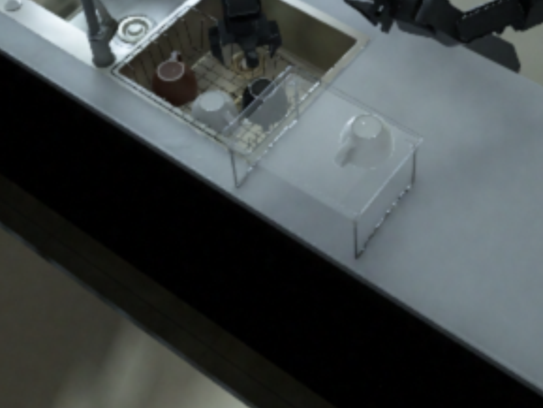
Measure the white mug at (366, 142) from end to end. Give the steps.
Actual size ≈ 9.9 cm
Edges: (360, 167), (375, 115)
Apparent size = √((375 - 360)² + (167 - 115)²) = 54 px
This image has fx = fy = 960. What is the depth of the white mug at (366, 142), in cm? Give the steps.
Depth = focal length · actual size / apparent size = 960 · 9.9 / 54 = 176.0 cm
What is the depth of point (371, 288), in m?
1.81
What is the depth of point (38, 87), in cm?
215.9
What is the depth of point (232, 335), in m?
2.62
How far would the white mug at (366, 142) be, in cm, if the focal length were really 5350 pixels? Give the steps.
Depth = focal length · actual size / apparent size = 5350 · 9.9 / 54 = 980.8 cm
